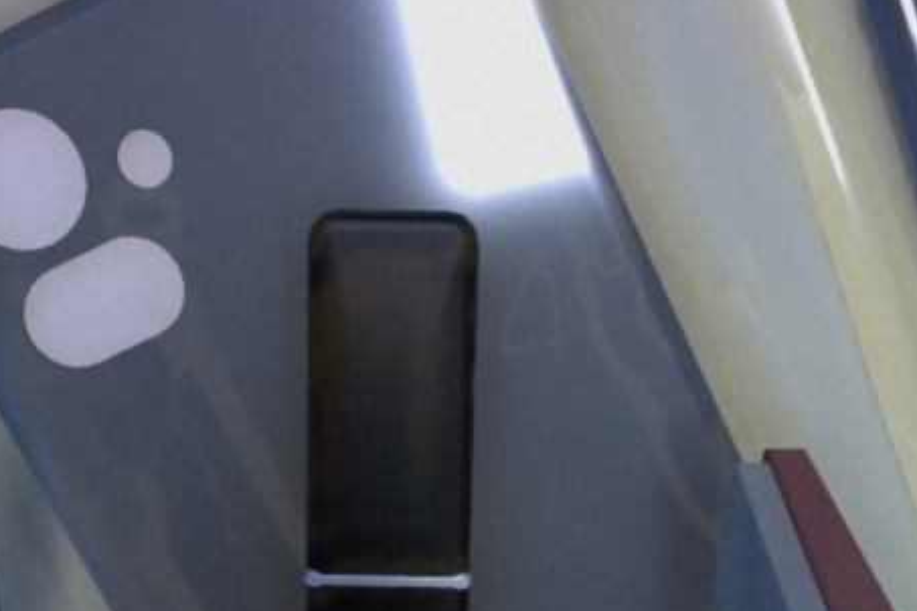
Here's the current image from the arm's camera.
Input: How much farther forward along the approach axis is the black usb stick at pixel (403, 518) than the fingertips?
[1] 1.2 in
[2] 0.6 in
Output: 2
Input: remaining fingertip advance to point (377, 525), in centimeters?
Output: 1.4 cm
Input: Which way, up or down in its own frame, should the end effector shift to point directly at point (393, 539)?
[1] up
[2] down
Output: 2
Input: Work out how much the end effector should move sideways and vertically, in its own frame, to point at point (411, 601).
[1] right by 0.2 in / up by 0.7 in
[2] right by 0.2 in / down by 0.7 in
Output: 2
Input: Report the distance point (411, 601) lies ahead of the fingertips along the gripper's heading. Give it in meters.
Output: 0.011 m
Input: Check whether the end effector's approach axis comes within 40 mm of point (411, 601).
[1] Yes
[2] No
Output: 1
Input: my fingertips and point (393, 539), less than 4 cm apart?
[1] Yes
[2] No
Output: 1
